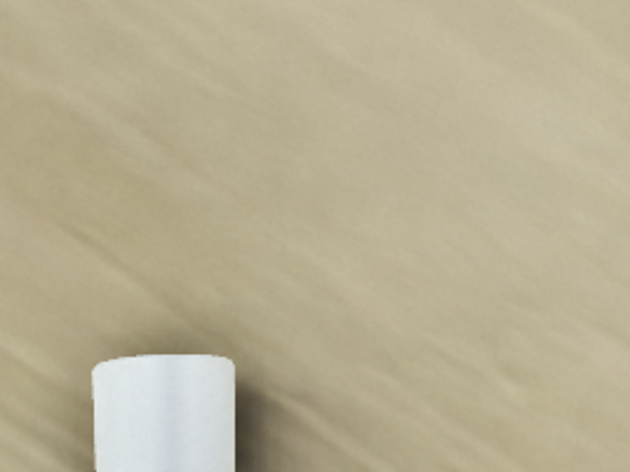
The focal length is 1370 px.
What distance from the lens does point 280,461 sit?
0.622ft

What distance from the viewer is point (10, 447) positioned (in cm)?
19.6

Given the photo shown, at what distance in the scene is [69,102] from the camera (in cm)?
20.5

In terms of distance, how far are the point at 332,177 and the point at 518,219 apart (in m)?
0.027

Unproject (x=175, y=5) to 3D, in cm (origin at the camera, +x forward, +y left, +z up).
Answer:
(20.6, 2.0, 3.4)

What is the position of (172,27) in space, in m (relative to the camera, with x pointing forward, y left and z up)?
(0.205, 0.021, 0.031)

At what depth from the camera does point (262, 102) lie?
0.659 feet

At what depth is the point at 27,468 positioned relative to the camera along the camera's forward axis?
19.5 cm

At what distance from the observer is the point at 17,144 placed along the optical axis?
0.205 meters

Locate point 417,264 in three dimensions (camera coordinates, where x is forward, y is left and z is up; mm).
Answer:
(193, -14, -4)

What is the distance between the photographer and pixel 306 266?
0.639 ft

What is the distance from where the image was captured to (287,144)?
19.9cm

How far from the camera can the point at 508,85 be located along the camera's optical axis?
0.643ft
